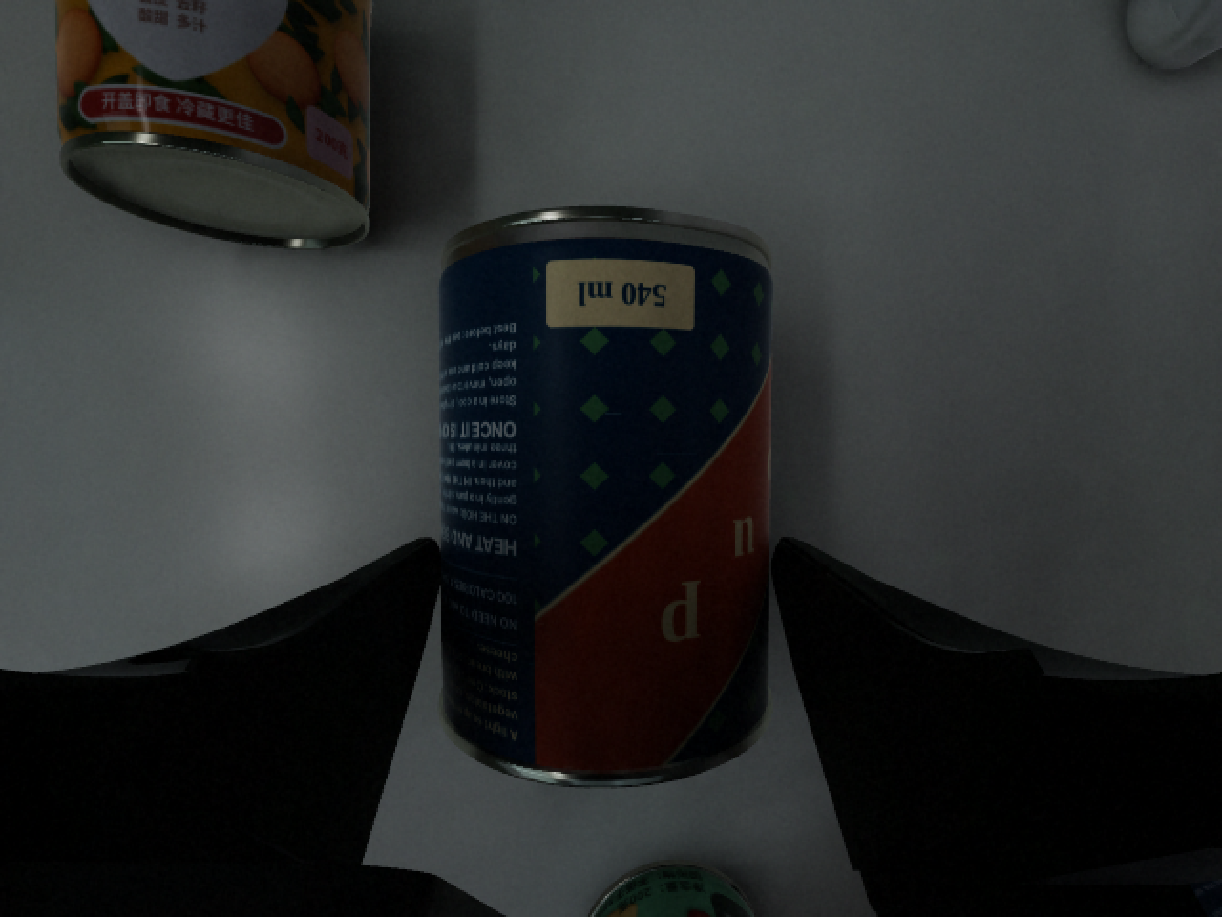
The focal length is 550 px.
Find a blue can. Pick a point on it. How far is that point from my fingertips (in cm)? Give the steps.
Where the fingertips would meet: pixel (609, 535), depth ≈ 14.3 cm
Blue can: pixel (631, 623), depth ≈ 10.7 cm
Ahead = object depth - fingertip depth = 10.7 - 14.3 = -3.6 cm
Right of the fingertips ≈ 0.4 cm
Down from the fingertips ≈ 1.2 cm
Straight-line distance = sqrt(ahead^2 + right^2 + down^2) = sqrt((-3.6)^2 + 0.4^2 + 1.2^2) = 3.8 cm
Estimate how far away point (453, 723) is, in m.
0.125
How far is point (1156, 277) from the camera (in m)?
0.205
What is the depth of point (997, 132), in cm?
19.8
